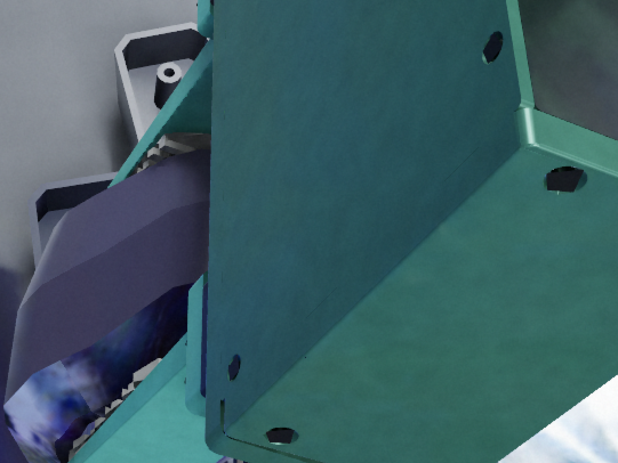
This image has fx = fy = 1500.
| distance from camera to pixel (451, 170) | 19.7 cm |
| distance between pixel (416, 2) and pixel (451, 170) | 3.5 cm |
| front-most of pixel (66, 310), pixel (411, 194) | pixel (411, 194) |
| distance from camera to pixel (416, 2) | 22.1 cm |
